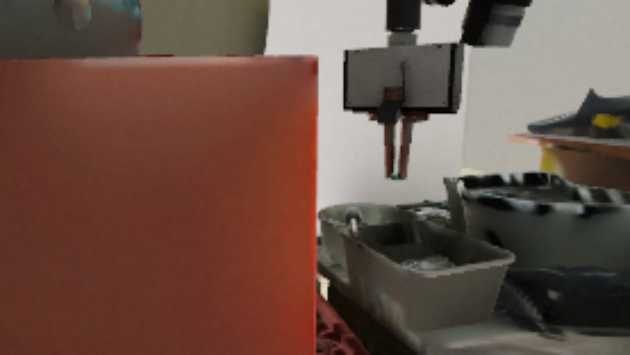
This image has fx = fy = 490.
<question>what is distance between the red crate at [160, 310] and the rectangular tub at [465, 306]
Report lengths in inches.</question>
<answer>12.7</answer>
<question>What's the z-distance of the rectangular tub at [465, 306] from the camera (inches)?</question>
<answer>20.7</answer>
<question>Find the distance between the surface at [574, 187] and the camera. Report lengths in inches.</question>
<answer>24.8</answer>
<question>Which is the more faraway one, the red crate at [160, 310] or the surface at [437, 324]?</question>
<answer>surface at [437, 324]</answer>
